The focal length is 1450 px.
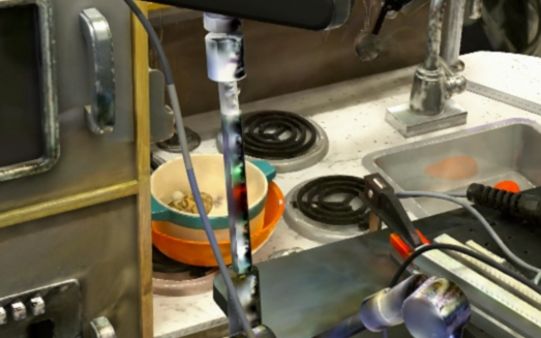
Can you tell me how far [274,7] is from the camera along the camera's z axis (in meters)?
0.92

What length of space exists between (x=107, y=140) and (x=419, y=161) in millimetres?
570

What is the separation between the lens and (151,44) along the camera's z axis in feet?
5.64

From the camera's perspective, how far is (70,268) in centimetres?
133.7

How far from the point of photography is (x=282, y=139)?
1741 millimetres

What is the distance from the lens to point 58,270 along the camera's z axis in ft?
4.37

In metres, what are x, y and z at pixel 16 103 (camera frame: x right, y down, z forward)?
(-0.214, -0.055, 1.223)

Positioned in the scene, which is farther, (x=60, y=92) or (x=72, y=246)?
(x=72, y=246)

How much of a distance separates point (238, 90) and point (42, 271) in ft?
1.58

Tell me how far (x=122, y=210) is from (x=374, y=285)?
24.5 cm

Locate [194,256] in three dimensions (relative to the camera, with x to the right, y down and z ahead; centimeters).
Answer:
(-7.6, 8.9, 146.9)

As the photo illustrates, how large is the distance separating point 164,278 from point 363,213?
0.24 metres

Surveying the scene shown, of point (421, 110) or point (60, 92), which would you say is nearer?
point (60, 92)

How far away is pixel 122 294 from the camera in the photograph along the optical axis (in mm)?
1380

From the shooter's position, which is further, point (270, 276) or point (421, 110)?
point (421, 110)

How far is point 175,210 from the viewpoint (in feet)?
4.78

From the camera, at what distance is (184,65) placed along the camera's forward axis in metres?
1.76
